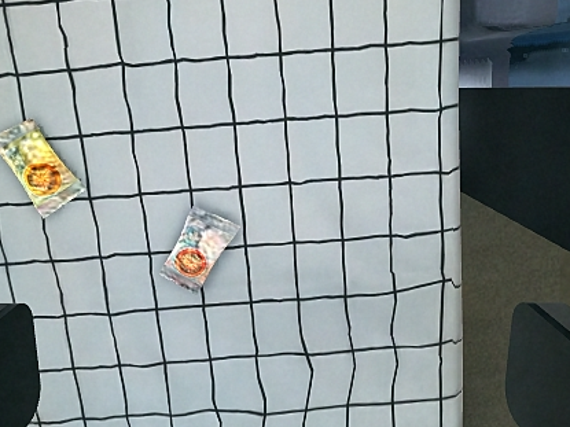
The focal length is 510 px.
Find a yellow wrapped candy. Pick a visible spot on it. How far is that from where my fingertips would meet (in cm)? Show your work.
Where the fingertips would meet: pixel (273, 336), depth ≈ 9.7 cm
Yellow wrapped candy: pixel (24, 148), depth ≈ 36.6 cm
Forward = object depth - fingertip depth = 36.6 - 9.7 = 26.9 cm
Right of the fingertips ≈ -18.3 cm
Down from the fingertips ≈ -6.5 cm
Total distance = √(forward² + right² + down²) = √(26.9² + (-18.3)² + (-6.5)²) = 33.2 cm
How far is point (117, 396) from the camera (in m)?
0.42
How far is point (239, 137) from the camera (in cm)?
37.7
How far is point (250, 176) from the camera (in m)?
0.38
